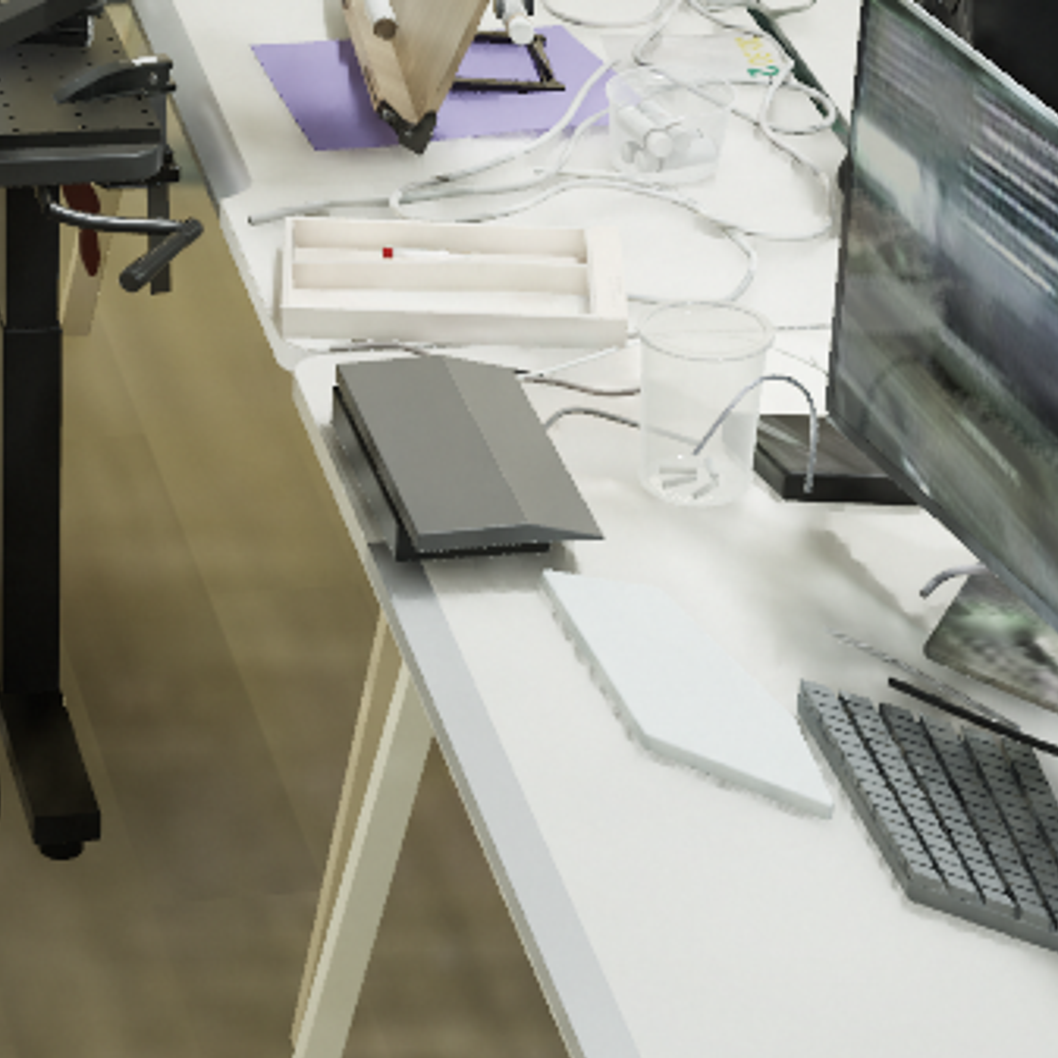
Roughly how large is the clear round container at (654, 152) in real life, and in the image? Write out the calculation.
Physical size ≈ 10.7 cm
Edge pixels: (609, 125), (727, 125)
Size in pixels = 727 − 609 = 118 px
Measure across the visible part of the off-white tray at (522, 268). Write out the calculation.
Physical size ≈ 29.3 cm
Edge pixels: (282, 277), (624, 288)
Size in pixels = √((624 − 282)² + (288 − 277)²) = 342 px
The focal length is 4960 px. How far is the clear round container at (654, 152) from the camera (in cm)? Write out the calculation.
Distance from the camera = focal length × physical size / size in pixels = 4960 × 10.7 / 118 = 449.8 cm
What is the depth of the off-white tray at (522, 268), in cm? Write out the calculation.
Distance from the camera = focal length × physical size / size in pixels = 4960 × 29.3 / 342 = 424.9 cm
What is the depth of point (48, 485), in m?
4.834
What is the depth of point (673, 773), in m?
3.540
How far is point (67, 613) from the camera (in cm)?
521.8
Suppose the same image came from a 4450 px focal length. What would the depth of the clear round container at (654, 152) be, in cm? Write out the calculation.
Distance from the camera = focal length × physical size / size in pixels = 4450 × 10.7 / 118 = 403.5 cm
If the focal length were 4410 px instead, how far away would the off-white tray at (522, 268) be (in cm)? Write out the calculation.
Distance from the camera = focal length × physical size / size in pixels = 4410 × 29.3 / 342 = 377.8 cm
